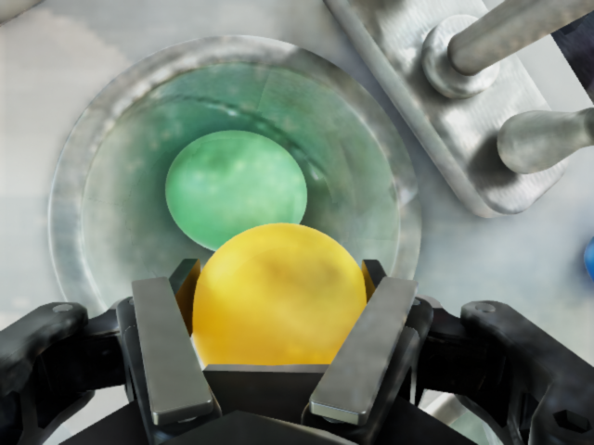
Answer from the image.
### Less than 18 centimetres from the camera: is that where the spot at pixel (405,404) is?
Yes.

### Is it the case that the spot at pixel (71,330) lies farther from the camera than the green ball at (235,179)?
No.

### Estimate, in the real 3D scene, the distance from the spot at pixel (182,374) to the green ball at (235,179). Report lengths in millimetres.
135 millimetres.

